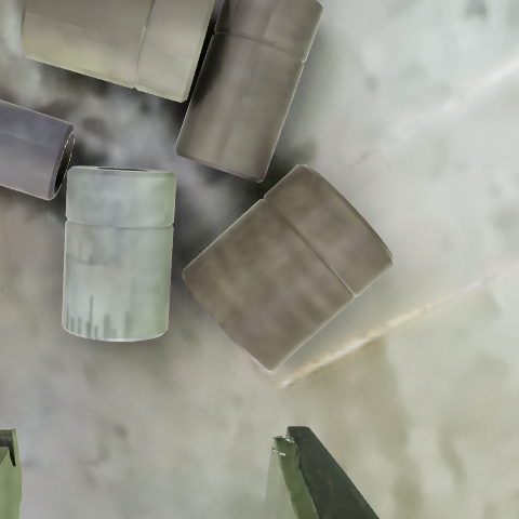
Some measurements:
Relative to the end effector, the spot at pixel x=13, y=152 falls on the left.
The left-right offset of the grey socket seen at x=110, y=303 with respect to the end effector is 10 mm to the left.
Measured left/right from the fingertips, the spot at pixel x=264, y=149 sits 24 mm to the right.
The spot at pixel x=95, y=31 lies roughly 100 mm from the fingertips.
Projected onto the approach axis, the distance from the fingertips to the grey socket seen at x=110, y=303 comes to 73 mm.
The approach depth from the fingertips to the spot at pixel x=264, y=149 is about 94 mm.
